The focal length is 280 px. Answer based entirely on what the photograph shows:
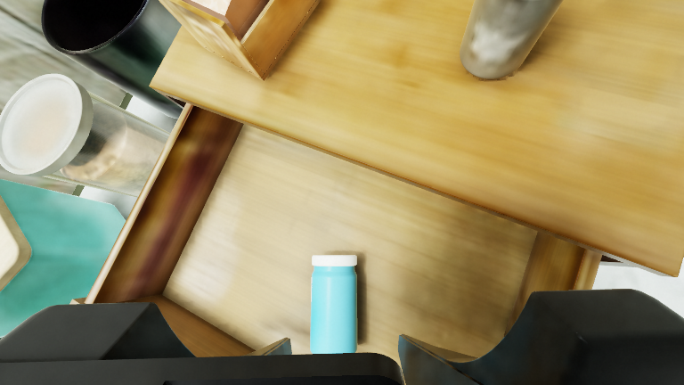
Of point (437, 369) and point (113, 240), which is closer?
point (437, 369)

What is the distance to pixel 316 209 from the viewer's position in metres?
0.303

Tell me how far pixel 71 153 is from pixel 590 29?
0.433m

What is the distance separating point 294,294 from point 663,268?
270mm

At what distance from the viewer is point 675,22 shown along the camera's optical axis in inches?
7.05

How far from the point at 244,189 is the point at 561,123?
294 mm

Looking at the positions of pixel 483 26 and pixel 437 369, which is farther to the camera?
pixel 483 26

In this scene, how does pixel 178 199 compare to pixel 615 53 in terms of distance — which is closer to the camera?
pixel 615 53

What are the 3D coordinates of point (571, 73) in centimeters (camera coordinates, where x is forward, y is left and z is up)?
(18.5, -15.0, 7.8)

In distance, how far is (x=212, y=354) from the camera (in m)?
0.250

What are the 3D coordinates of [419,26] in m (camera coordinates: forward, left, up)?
(0.213, -0.059, 0.126)

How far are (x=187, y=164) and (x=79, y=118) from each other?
100 mm

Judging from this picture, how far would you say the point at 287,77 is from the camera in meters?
0.227

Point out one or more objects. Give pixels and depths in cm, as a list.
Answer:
- wooden caddy (278, 33): 21.6 cm
- blue container (332, 282): 24.3 cm

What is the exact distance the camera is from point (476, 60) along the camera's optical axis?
181mm

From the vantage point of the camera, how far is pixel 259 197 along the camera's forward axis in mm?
319

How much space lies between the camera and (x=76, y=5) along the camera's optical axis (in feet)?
1.069

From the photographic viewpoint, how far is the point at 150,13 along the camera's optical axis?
0.278 metres
